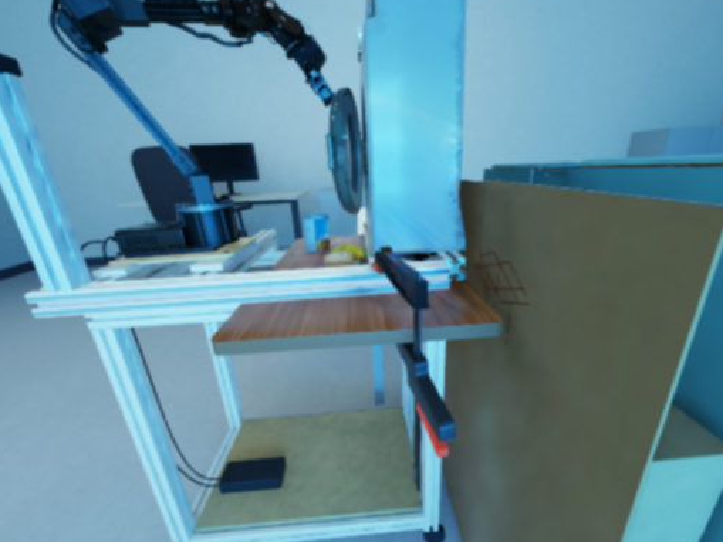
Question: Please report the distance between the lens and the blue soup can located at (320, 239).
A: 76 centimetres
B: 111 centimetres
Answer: A: 76 centimetres

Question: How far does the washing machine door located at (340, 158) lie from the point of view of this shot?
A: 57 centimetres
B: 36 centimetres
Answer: A: 57 centimetres

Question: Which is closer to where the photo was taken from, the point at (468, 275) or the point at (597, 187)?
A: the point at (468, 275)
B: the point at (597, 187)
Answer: B: the point at (597, 187)

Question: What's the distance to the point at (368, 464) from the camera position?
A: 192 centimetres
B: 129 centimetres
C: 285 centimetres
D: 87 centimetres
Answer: D: 87 centimetres

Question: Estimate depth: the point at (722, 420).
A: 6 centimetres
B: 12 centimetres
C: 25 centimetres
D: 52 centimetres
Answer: C: 25 centimetres

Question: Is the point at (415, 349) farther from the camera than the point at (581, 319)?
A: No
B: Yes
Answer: B: Yes

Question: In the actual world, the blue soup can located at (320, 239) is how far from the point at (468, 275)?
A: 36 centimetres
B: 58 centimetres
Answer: A: 36 centimetres

